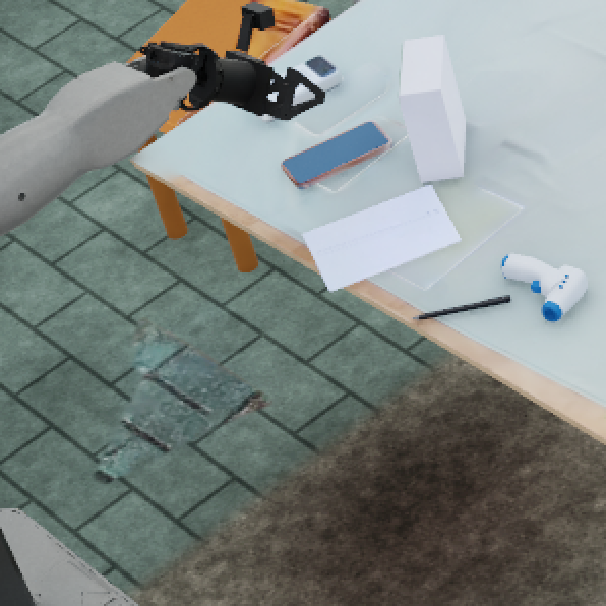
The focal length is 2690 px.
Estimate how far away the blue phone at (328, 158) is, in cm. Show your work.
True size ≈ 17.0 cm
Opposite edges: (288, 177), (384, 132)
Apparent size = √((384 - 288)² + (177 - 132)²) = 106 px
Distance = focal length · true size / apparent size = 2690 · 17.0 / 106 = 431.4 cm
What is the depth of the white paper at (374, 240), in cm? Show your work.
True size ≈ 21.3 cm
Opposite edges: (315, 263), (445, 213)
Apparent size = √((445 - 315)² + (263 - 213)²) = 139 px
Distance = focal length · true size / apparent size = 2690 · 21.3 / 139 = 412.2 cm
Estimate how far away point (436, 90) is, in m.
4.055
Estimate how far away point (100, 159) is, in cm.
334.8
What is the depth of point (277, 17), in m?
4.890
